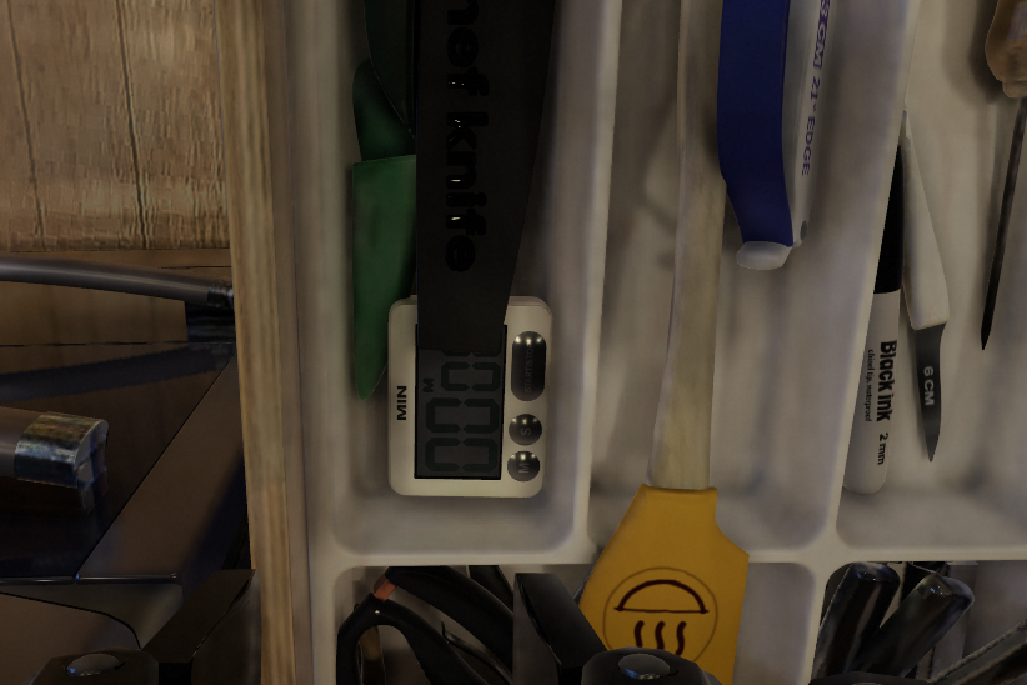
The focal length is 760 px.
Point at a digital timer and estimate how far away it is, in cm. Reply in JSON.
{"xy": [476, 423], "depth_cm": 29.4}
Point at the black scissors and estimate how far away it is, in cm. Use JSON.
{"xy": [454, 594], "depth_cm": 29.3}
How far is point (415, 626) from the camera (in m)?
0.294
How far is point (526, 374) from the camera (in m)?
0.285
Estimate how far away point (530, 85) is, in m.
0.264
